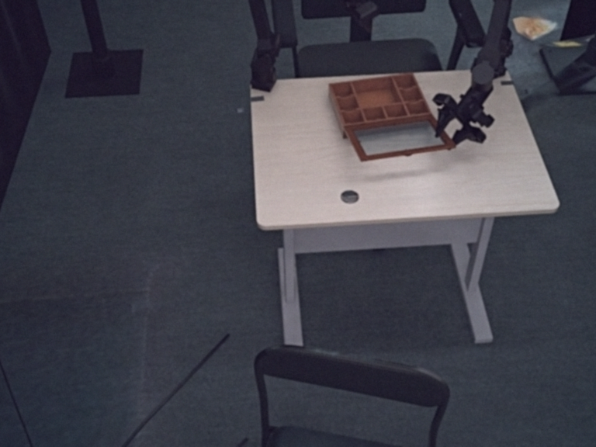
**Question:** how far away is the folding chair at (275, 363) from the camera in this shot
**Answer:** 1.81 metres

**Question:** What depth does the camera see the brown wooden compartment box at (371, 103) at?
**Answer:** 2.43 metres

**Question:** Estimate depth: the point at (378, 84).
**Answer:** 2.45 metres

**Question:** Please report the distance between the lens and the point at (486, 84).
**Answer:** 2.10 metres

**Question:** Depth of the point at (288, 128) from the viewer?
**Answer:** 2.36 metres

